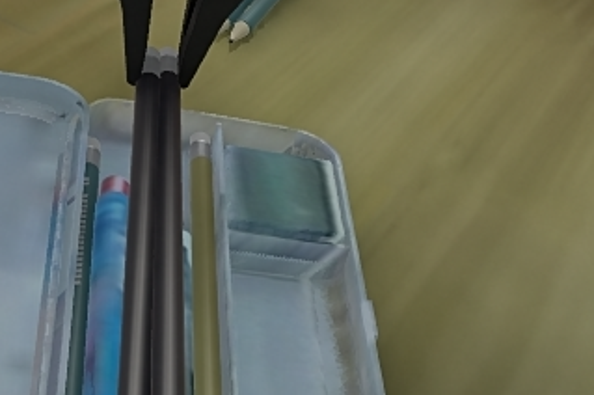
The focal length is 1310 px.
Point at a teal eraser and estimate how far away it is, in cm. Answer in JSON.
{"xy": [297, 202], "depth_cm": 42.7}
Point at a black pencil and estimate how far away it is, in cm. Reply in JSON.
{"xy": [166, 252], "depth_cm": 32.2}
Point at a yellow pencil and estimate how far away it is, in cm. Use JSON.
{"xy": [203, 341], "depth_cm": 36.2}
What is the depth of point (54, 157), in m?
0.42
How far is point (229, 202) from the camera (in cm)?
41.7
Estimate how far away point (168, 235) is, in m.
0.33
